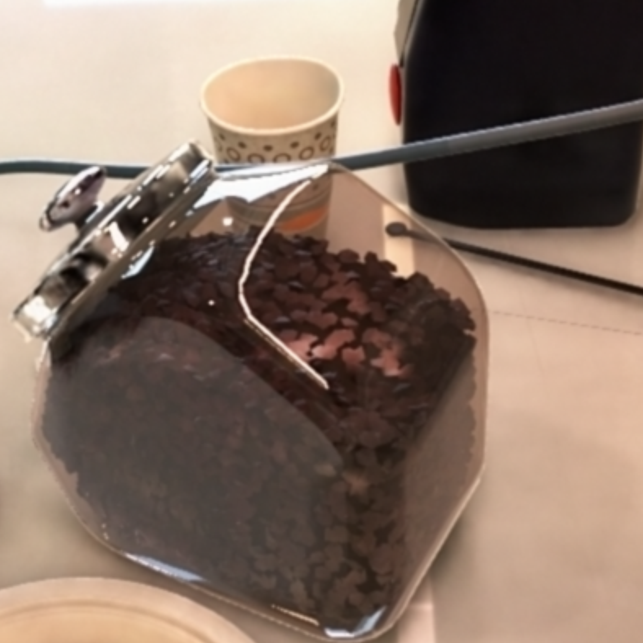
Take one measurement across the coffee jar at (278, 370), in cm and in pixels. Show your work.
Physical size ≈ 21.6 cm
Endpoints: (160, 572), (382, 194)
Size in pixels = √((382 − 160)² + (572 − 194)²) = 438 px
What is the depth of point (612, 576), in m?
0.693
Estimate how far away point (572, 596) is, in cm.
68.6
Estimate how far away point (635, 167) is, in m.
0.888
